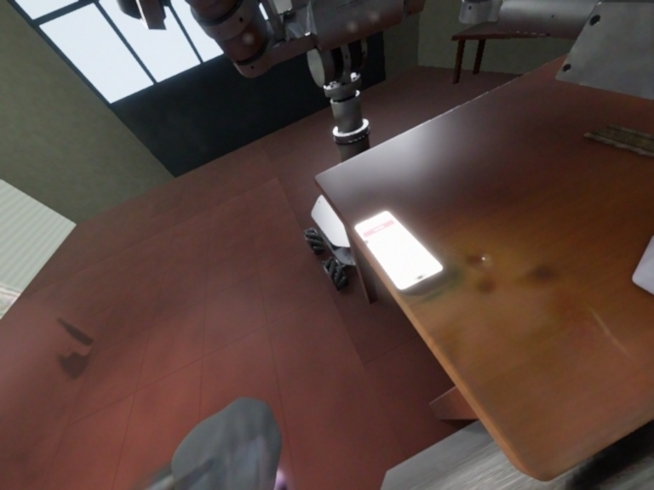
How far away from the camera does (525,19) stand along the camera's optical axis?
0.669 feet

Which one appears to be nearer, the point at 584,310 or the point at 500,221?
the point at 584,310

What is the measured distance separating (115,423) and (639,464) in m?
1.771

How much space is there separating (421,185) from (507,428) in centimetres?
37.6

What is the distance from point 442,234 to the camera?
34.1cm

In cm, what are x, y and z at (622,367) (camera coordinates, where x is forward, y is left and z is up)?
(19.5, -27.9, -11.6)

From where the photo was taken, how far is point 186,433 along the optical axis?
94.5cm

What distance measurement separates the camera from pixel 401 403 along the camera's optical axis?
2.637 feet

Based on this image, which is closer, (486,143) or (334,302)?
(486,143)

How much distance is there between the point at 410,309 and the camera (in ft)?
0.924

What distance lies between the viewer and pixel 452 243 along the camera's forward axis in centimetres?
32.6

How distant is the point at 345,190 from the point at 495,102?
0.478 metres

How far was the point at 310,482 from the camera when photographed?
29.06 inches

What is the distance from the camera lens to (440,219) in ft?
1.183

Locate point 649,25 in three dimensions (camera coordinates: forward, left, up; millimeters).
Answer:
(127, -198, 135)

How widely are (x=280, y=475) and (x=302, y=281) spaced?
82.4 centimetres

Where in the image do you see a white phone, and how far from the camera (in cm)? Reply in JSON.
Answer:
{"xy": [397, 241], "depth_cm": 34.5}

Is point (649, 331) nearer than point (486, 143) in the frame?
Yes
